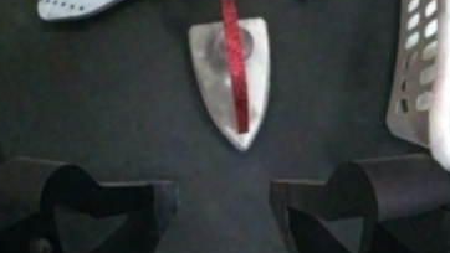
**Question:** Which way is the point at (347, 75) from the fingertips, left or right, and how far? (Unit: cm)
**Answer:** Right by 12.3 cm.

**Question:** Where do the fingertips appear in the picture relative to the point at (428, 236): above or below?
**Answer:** Above.

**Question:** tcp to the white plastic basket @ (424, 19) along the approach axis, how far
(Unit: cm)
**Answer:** 7.1 cm.

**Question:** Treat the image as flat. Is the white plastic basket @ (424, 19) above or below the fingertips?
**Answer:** Above.

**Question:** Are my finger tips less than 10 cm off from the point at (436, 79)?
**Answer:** No.

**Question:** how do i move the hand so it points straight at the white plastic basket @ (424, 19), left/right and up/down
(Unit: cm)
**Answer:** Right by 19.6 cm and up by 13.4 cm.

